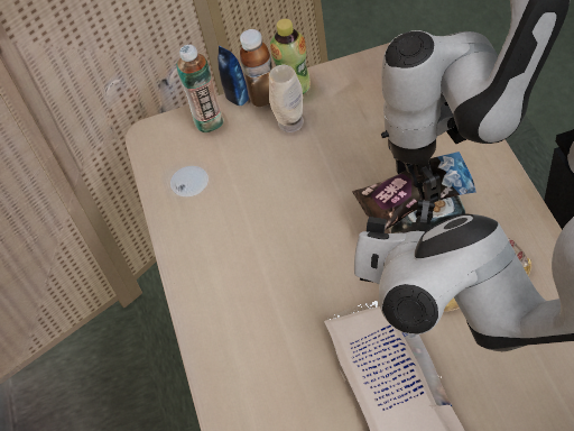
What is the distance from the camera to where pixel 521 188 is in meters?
1.580

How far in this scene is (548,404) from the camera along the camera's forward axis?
1340mm

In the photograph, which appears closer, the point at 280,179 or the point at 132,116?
the point at 280,179

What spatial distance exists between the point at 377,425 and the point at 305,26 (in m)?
1.430

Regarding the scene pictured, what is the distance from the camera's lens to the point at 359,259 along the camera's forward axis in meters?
1.211

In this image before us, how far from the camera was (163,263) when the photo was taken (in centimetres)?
158.4

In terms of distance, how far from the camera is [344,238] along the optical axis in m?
1.565

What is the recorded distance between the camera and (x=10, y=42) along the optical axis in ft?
5.426

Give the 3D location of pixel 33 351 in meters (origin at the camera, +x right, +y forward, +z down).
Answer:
(-0.666, 2.262, 0.358)

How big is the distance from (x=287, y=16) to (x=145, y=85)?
539 millimetres

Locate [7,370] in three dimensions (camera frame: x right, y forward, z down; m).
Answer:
(-0.725, 2.235, 0.403)

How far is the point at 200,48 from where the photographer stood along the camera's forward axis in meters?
2.058

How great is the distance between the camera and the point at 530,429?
52.02 inches

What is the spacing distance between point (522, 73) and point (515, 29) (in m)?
0.064

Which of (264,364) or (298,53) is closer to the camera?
(264,364)

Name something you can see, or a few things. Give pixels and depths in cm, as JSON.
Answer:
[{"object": "tea bottle", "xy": [202, 78], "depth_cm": 163.0}, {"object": "white bottle", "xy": [285, 98], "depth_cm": 163.9}, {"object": "brown bottle", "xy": [259, 81], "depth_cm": 171.2}, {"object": "blue package", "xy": [230, 88], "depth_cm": 174.8}]

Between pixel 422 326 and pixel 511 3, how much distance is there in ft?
1.438

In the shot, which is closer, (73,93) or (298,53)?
(298,53)
